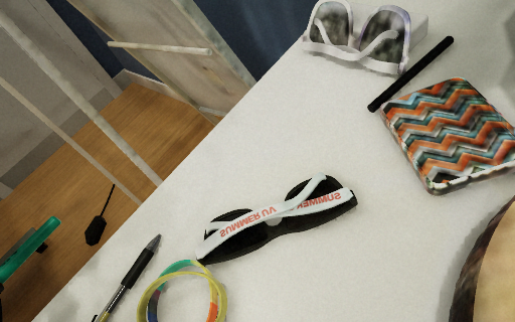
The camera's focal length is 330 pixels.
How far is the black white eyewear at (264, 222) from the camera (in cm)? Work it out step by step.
Actual size ≈ 13.9 cm
Opposite edges: (195, 253), (346, 187)
Apparent size = √((346 - 195)² + (253 - 187)²) = 165 px
Depth = focal length × actual size / apparent size = 330 × 13.9 / 165 = 27.8 cm
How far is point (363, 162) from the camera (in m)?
0.303
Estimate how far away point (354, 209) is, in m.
0.277
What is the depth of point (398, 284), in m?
0.231
